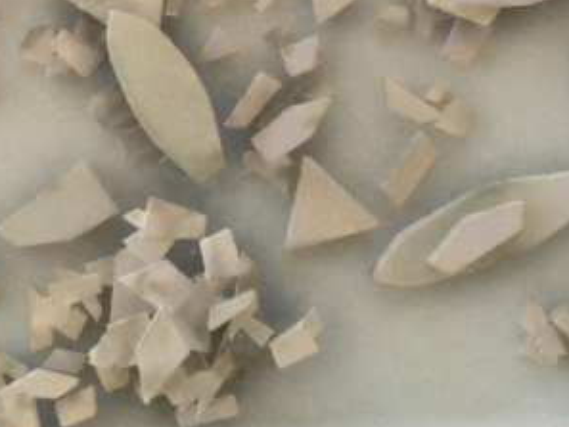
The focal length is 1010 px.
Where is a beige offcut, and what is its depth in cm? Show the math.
Pixel: (508, 215)
Opposite edges: (430, 264), (523, 202)
Span in the image = sqrt((523 - 430)^2 + (264 - 202)^2) = 112 px
Actual span ≈ 2.1 cm
Distance = focal length * actual span / span in the image = 1010 * 2.1 / 112 = 18.9 cm
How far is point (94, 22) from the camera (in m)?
0.192
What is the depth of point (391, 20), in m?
0.189
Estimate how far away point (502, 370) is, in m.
0.193
